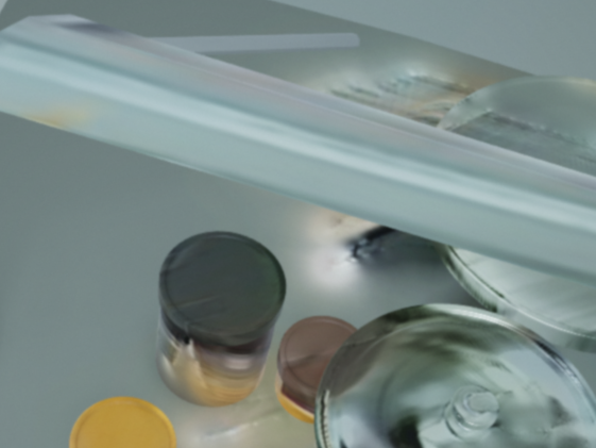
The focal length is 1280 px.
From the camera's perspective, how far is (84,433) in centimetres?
64.7

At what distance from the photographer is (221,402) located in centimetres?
73.8

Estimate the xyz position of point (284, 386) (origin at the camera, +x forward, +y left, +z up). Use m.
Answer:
(0.735, 0.008, -0.093)

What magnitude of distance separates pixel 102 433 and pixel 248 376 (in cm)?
10.7

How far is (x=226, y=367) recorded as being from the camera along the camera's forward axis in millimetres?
708

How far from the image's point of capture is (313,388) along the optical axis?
715 mm

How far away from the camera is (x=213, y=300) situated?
691mm

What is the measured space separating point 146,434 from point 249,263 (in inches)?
4.54

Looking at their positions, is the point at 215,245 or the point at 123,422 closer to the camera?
the point at 123,422

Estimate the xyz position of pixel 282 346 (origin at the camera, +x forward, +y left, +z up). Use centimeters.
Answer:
(73.0, 0.9, -7.0)

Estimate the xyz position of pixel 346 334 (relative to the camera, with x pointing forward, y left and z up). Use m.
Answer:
(0.742, -0.028, -0.064)

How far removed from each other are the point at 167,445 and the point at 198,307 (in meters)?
0.079

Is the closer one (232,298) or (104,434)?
(104,434)

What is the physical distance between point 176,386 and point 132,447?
0.092 metres

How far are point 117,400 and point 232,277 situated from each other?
9.4 centimetres

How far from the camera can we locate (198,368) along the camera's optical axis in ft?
2.329

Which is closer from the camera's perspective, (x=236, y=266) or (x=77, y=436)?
(x=77, y=436)

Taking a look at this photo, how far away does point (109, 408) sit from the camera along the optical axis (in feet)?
2.159

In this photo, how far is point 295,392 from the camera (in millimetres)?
721

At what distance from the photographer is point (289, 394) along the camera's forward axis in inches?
28.84
